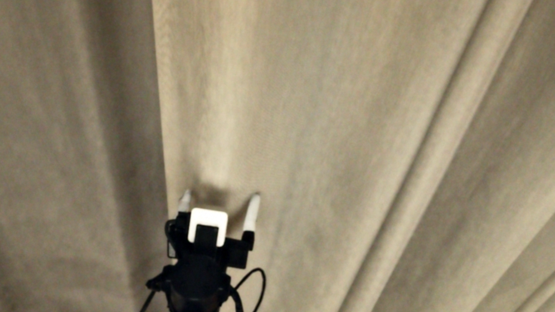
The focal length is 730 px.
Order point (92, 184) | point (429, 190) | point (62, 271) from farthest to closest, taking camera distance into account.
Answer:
point (62, 271)
point (92, 184)
point (429, 190)

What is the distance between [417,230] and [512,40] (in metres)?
0.461

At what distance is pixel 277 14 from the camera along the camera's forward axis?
2.253ft

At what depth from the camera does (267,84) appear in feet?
2.560

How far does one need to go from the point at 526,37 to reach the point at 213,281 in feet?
1.436

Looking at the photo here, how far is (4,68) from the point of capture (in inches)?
39.57

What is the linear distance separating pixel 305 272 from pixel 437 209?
0.263 meters

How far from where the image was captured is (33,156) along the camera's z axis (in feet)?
3.898

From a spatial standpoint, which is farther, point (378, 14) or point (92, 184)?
point (92, 184)

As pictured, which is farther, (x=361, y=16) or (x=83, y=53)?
(x=83, y=53)

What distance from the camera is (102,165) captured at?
1.137m

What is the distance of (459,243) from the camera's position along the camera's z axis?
45.76 inches

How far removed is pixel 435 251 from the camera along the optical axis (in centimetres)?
126.0

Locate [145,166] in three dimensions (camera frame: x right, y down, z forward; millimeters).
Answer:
(-228, 19, 1259)

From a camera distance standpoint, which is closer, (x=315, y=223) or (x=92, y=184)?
(x=315, y=223)

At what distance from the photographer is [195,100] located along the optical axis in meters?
0.827

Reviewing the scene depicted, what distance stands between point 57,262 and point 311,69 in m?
0.911

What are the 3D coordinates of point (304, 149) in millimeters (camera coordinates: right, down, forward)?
(37, -10, 1006)

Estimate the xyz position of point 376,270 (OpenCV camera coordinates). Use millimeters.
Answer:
(147, 169, 1078)

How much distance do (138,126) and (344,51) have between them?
0.447 metres

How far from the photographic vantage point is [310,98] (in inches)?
35.23

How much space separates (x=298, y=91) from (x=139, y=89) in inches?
12.81

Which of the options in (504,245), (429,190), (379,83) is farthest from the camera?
(504,245)
